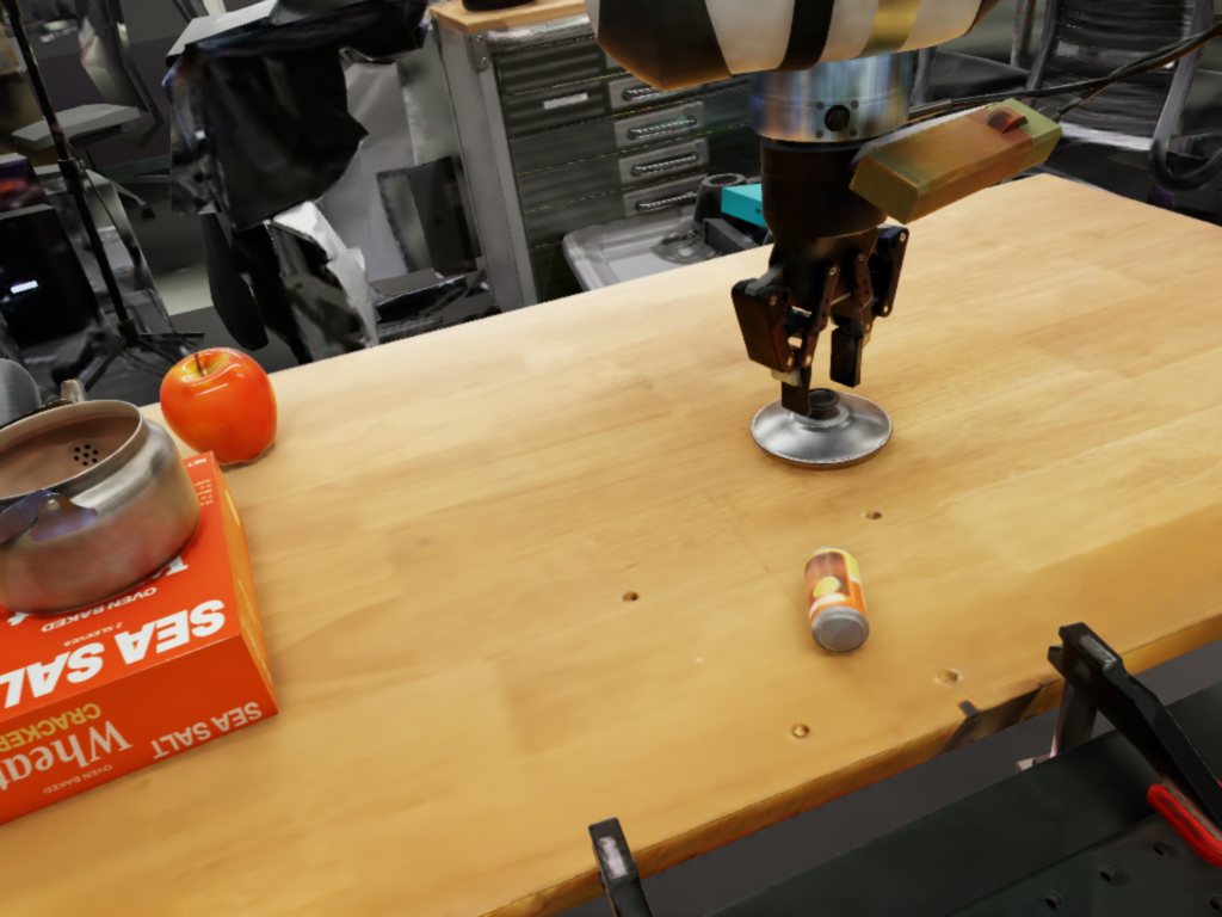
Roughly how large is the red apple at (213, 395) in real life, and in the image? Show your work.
True size ≈ 8.8 cm
Endpoints: (179, 361), (265, 448)
Size in the image = sqrt((265 - 179)^2 + (448 - 361)^2) = 122 px
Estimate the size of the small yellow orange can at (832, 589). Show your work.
True size ≈ 5.8 cm
Endpoints: (826, 547), (843, 651)
Size in the image = sqrt((843 - 826)^2 + (651 - 547)^2) = 105 px
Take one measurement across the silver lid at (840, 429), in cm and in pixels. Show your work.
True size ≈ 9.4 cm
Endpoints: (750, 429), (892, 429)
Size in the image = 892 - 750 = 142 px
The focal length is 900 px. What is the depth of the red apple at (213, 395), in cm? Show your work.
Depth = focal length * true size / size in the image = 900 * 8.8 / 122 = 64.9 cm
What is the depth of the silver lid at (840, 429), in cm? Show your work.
Depth = focal length * true size / size in the image = 900 * 9.4 / 142 = 59.6 cm
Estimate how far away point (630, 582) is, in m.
0.53
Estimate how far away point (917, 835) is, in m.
0.38
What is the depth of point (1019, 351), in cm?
69.5
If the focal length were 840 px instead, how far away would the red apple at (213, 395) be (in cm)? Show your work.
Depth = focal length * true size / size in the image = 840 * 8.8 / 122 = 60.6 cm
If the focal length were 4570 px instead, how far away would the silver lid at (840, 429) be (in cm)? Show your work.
Depth = focal length * true size / size in the image = 4570 * 9.4 / 142 = 302.5 cm
